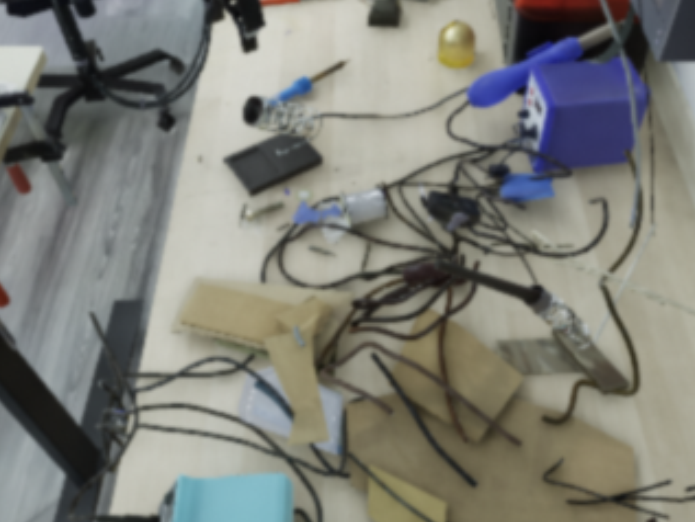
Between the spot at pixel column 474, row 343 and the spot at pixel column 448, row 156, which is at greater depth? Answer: spot at pixel column 448, row 156
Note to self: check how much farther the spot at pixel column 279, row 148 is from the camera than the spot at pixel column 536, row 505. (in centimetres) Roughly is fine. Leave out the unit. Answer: 36
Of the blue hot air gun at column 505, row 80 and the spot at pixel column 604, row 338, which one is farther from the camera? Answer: blue hot air gun at column 505, row 80
